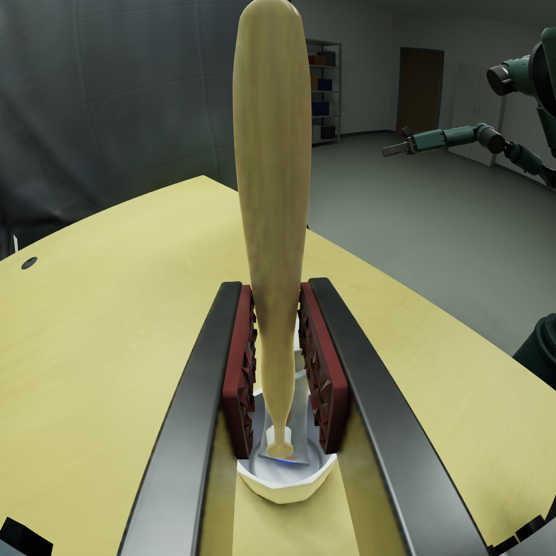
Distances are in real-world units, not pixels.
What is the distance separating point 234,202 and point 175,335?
1.504ft

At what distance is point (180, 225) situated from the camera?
0.665 m

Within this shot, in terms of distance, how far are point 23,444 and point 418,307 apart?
63.0cm

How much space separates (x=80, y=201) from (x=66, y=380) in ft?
2.916

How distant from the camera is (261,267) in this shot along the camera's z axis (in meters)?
0.060

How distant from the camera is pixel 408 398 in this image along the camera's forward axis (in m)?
0.299

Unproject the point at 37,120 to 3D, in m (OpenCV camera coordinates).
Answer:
(-0.901, -0.590, 0.679)

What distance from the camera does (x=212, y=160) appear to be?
1.269 metres

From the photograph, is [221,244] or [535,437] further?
[221,244]

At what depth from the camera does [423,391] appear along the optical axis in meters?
0.303

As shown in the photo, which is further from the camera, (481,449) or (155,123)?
(155,123)

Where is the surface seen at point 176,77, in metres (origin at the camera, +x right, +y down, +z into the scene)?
(-0.439, -0.867, 0.967)

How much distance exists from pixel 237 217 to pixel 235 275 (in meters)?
0.230

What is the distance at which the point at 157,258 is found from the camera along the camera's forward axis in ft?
1.823

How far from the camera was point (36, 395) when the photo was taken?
29.4 centimetres

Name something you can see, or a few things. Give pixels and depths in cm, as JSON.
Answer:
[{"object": "wooden toothbrush", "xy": [263, 98], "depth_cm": 4.1}]

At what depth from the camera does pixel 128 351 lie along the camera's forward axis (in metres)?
0.369
